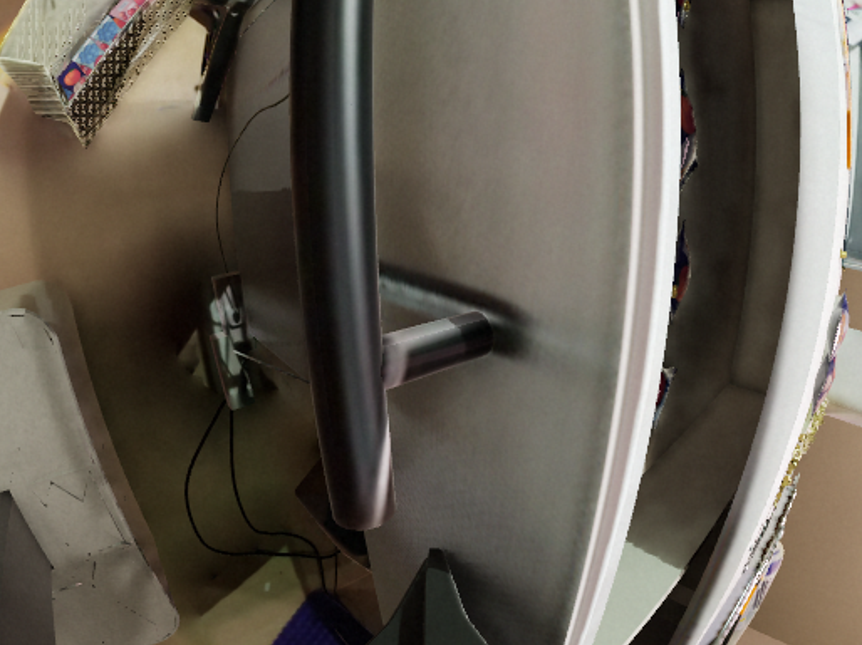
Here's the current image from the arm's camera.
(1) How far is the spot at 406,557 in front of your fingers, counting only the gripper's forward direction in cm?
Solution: 1.3
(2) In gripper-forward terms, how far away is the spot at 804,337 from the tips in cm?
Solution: 5.2
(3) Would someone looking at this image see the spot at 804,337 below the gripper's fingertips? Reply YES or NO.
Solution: NO
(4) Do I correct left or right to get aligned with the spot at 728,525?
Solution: right
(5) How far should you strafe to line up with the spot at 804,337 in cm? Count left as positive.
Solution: -14.1
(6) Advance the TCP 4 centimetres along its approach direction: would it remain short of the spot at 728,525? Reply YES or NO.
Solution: YES
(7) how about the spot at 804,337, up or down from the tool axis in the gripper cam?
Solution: up
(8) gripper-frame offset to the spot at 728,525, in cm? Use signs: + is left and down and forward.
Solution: -13.6, 5.3, 5.9
